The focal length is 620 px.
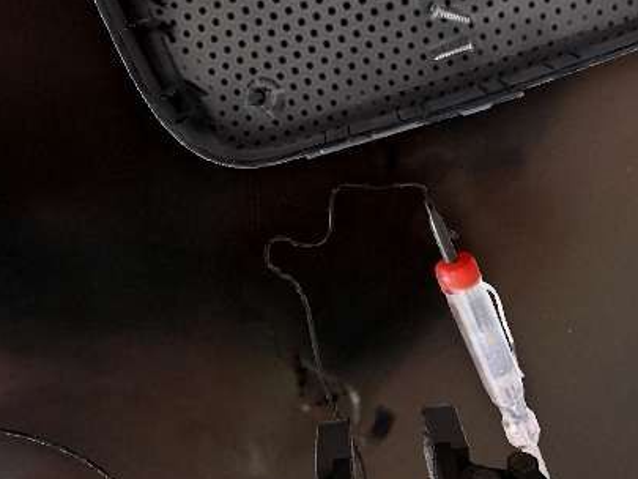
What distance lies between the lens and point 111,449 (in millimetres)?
233

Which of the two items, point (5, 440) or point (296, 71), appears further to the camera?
point (5, 440)

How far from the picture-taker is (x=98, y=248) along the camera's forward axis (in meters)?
0.207

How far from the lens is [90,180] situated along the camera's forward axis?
0.654ft

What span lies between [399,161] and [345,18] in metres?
0.046

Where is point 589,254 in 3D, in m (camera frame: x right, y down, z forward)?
(0.093, 0.005, 0.203)

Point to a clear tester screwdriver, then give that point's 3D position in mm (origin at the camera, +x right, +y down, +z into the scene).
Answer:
[463, 282], at (47, 14, 193)

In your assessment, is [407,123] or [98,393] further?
[98,393]

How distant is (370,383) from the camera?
0.729 ft

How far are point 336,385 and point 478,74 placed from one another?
0.118m

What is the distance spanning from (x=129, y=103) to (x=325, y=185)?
6.3 cm

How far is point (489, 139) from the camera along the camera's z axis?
19.1 centimetres

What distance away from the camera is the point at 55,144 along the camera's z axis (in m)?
0.196

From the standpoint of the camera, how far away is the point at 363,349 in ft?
0.714

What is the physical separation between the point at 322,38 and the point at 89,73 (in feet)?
0.227

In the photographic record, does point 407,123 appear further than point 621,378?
No

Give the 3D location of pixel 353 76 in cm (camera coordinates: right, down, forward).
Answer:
(1.1, -4.9, 18.3)

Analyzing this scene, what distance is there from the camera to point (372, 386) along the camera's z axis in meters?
0.223
